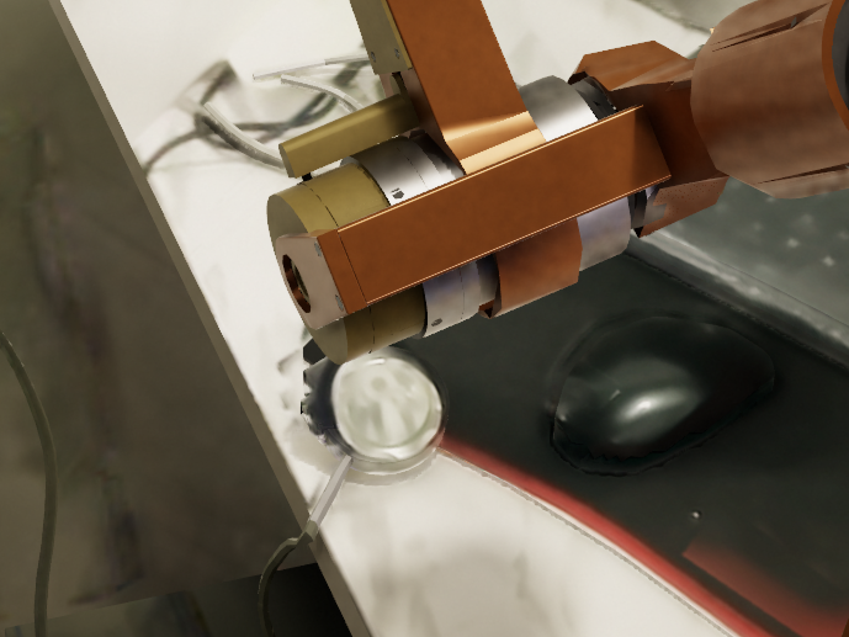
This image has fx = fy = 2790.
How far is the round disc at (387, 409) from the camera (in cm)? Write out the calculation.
Actual span ≈ 5.7 cm
Edges: (306, 423), (449, 400)
Apparent span = √((449 − 306)² + (423 − 400)²) = 145 px
Depth = focal length × actual span ÷ apparent span = 2790 × 5.7 ÷ 145 = 109.7 cm
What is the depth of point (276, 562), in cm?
109.1
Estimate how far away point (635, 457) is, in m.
1.091
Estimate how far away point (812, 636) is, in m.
1.025
